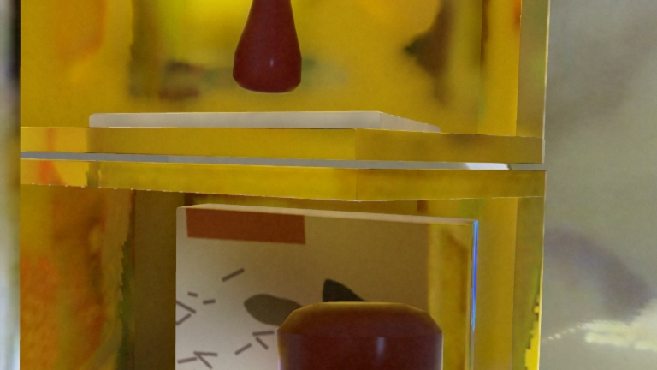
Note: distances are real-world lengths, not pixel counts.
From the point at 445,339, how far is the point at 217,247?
93 mm

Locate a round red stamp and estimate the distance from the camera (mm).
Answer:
(266, 46), 209 mm

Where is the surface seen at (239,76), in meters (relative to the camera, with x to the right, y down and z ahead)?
(-0.033, -0.041, 0.214)

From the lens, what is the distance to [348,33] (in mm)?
224

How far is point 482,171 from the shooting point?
0.140 metres

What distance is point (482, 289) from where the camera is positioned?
202 millimetres

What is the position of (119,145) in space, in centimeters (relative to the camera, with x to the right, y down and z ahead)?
(-5.4, -1.0, 14.8)

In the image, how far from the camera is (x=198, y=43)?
251mm

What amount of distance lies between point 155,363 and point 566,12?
212 millimetres

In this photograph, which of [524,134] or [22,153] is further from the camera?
[22,153]

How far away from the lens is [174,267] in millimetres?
252

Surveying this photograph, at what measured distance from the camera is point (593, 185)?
7.68 inches

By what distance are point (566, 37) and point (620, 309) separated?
0.312 ft

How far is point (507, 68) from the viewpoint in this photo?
182 millimetres

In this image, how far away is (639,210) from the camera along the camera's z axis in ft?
0.624

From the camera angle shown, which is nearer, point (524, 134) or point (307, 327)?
point (307, 327)

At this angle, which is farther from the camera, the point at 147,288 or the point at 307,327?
the point at 147,288

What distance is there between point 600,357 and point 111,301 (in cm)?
17.9
